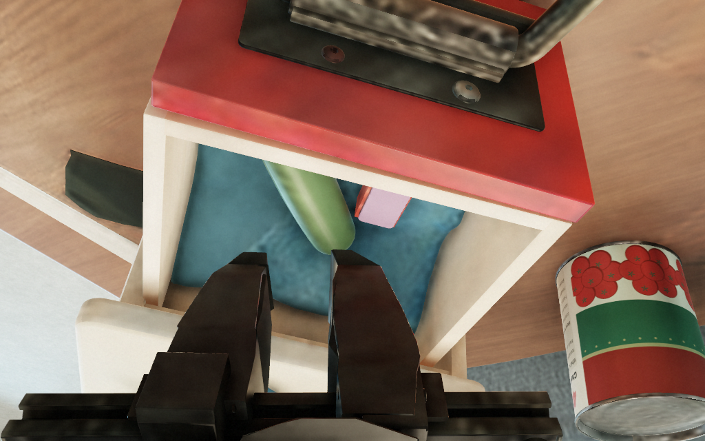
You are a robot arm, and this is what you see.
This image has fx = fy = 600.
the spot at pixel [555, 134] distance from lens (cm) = 16.7
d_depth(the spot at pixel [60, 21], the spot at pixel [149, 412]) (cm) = 12.8
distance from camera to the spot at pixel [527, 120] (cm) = 16.4
